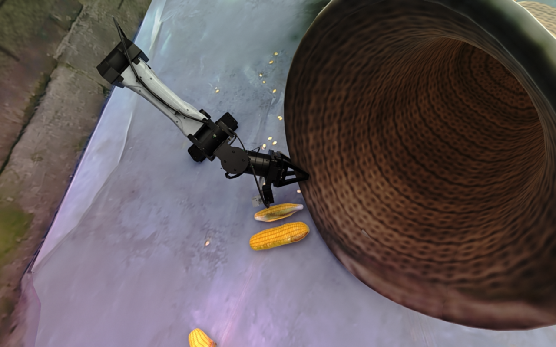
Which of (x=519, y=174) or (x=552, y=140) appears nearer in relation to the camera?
(x=552, y=140)

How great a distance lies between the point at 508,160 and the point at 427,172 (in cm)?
14.2

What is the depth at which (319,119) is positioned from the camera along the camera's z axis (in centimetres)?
58.5

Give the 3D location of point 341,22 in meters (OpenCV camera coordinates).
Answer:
(0.086, -0.203, 0.360)

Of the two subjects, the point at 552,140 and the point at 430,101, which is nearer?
the point at 552,140

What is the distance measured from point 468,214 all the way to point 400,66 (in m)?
0.304

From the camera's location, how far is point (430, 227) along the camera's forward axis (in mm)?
516

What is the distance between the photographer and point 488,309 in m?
0.338

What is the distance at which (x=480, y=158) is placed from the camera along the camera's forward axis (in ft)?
1.901

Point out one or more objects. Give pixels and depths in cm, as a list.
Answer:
- yellow corn ear [292, 235]: 67.1 cm

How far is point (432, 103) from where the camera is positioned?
67.1 cm

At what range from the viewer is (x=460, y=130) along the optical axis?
2.093 feet

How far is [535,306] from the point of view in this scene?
28.1cm

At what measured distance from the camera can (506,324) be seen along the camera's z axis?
0.311m

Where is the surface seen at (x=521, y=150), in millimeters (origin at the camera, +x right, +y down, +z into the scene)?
(466, -44, 512)

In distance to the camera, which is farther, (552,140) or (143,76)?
(143,76)

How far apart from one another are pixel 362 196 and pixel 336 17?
41.5 centimetres

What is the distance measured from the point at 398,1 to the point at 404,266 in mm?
438
